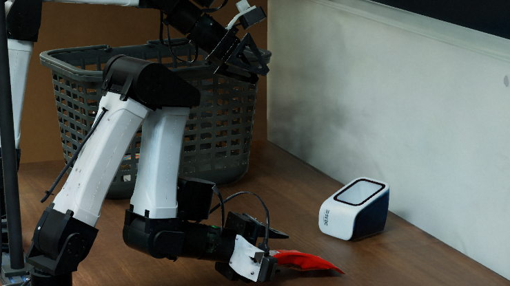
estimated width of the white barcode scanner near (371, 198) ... 0.4 feet
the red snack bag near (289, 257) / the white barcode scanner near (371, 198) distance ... 1.0 feet
